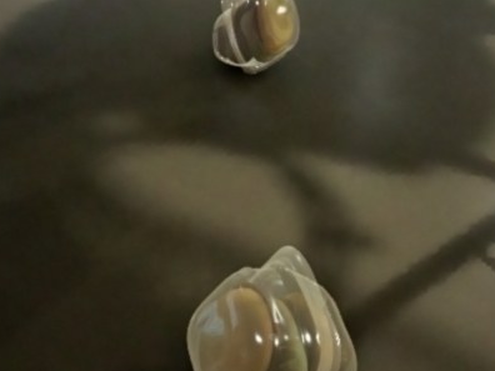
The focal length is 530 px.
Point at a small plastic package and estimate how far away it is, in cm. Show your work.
Location: (263, 13)
Edges: (213, 46), (296, 5)
Size in pixels = √((296 − 213)² + (46 − 5)²) = 93 px
Real size ≈ 4.2 cm
Depth = focal length × real size / size in pixels = 530 × 4.2 / 93 = 23.9 cm
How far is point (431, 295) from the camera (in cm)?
15.8
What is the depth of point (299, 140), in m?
0.21
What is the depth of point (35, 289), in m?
0.15
